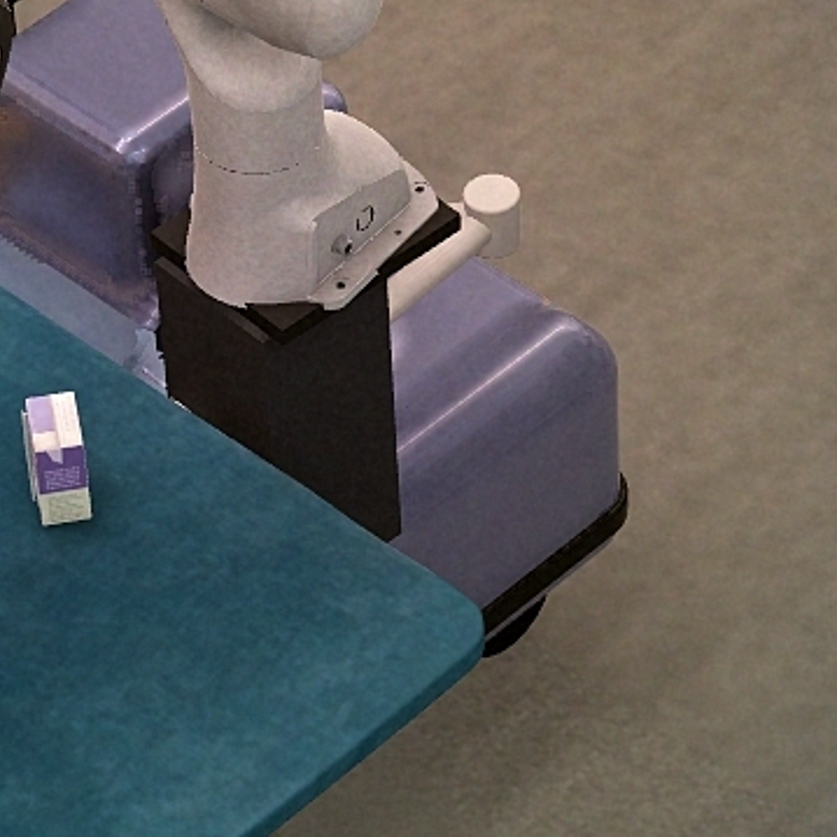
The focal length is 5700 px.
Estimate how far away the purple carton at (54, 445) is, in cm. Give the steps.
Actual span ≈ 10.4 cm
Edge pixels: (47, 396), (65, 521)
Apparent span = √((65 - 47)² + (521 - 396)²) = 126 px
Depth = focal length × actual span / apparent span = 5700 × 10.4 / 126 = 470.5 cm
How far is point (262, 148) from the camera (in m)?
4.680
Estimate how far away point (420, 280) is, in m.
5.070
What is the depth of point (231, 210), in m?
4.737
